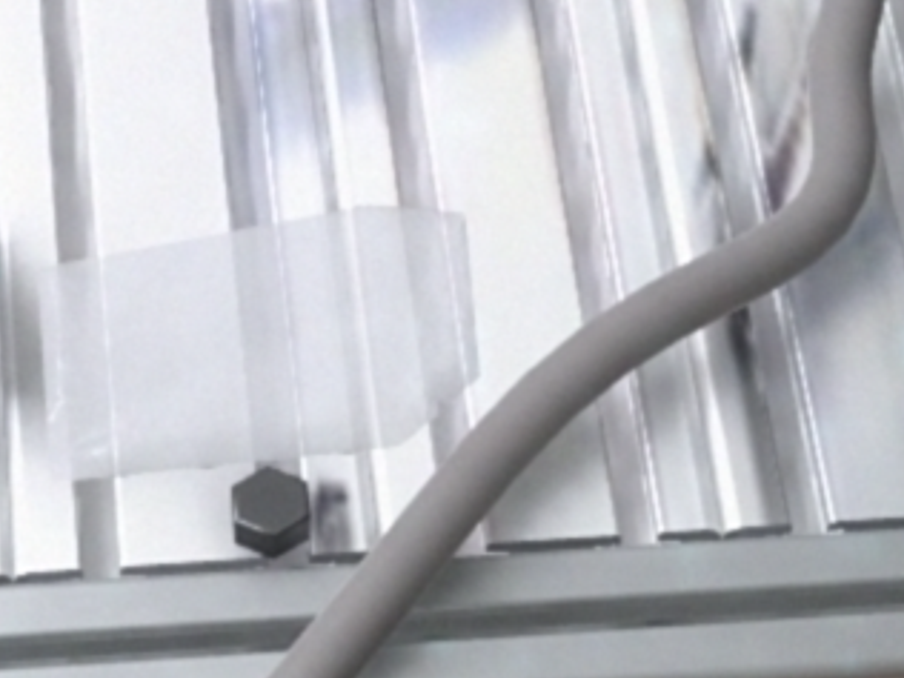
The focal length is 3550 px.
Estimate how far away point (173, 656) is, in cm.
80.6
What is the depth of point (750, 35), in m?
0.89
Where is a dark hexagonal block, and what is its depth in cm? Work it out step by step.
Position in the image: (287, 510)
Edges: (271, 469), (271, 559)
Apparent span = 559 - 469 = 90 px
Real span ≈ 2.1 cm
Distance from the camera = focal length * real span / apparent span = 3550 * 2.1 / 90 = 82.8 cm
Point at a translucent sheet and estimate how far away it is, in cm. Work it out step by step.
Position in the image: (379, 359)
Edges: (43, 361), (474, 317)
Apparent span = sqrt((474 - 43)^2 + (361 - 317)^2) = 433 px
Real span ≈ 10.1 cm
Distance from the camera = focal length * real span / apparent span = 3550 * 10.1 / 433 = 82.8 cm
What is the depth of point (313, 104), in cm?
87.7
